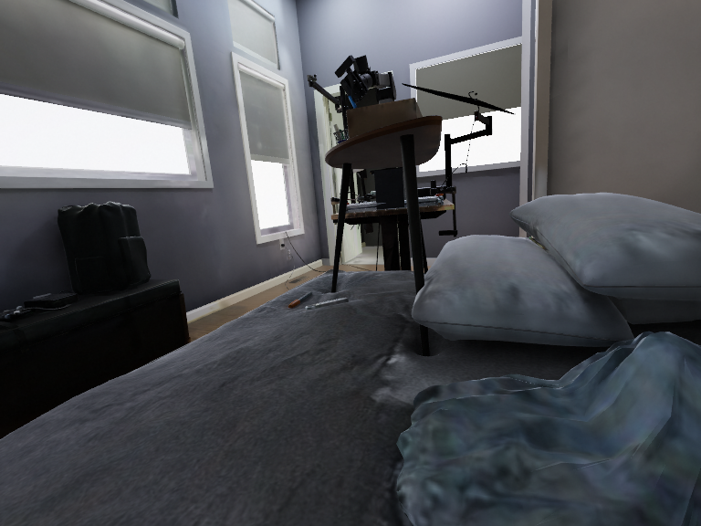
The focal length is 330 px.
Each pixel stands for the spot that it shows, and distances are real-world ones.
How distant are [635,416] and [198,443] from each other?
56.0cm

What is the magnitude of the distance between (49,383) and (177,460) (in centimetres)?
139.3

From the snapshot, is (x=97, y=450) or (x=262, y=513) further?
(x=97, y=450)

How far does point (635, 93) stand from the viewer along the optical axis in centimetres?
189.1

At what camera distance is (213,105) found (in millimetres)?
2707

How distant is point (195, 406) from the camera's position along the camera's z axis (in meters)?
0.575

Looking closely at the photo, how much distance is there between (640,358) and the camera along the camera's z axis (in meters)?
0.417

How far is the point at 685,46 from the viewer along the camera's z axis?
1770 mm

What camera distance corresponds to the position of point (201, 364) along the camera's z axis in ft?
2.409

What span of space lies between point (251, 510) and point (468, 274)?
0.576 m

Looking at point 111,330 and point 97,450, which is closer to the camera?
point 97,450

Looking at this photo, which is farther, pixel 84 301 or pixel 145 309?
pixel 145 309

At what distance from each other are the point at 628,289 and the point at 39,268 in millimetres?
2370

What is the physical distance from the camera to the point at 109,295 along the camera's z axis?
168.3 centimetres

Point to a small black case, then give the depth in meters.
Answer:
(69, 297), 1.541 meters

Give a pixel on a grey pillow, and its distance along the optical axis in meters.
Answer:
[517,284], 0.670 meters

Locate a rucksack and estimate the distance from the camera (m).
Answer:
(103, 238), 1.694 m

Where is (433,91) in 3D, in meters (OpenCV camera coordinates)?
(0.399, -0.827, 1.585)

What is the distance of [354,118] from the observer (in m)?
0.953

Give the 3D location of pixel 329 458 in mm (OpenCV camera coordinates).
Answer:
(-28, 253, 424)
